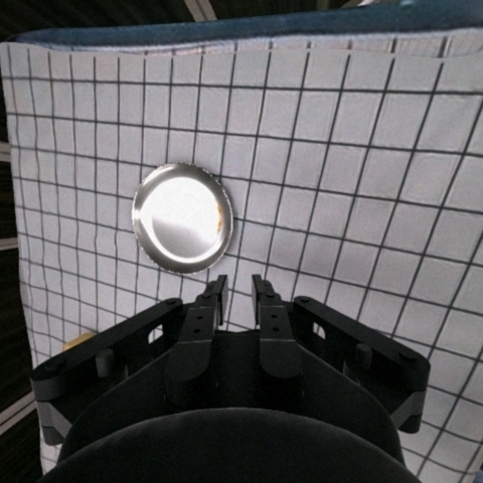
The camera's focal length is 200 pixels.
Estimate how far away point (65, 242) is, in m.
0.320
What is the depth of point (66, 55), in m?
0.260
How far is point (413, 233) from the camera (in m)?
0.197
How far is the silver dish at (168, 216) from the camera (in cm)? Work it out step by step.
Actual size ≈ 14.3 cm
Opposite edges: (182, 162), (182, 274)
Apparent size = 274 - 162 = 112 px
Distance = focal length × actual size / apparent size = 200 × 14.3 / 112 = 25.5 cm
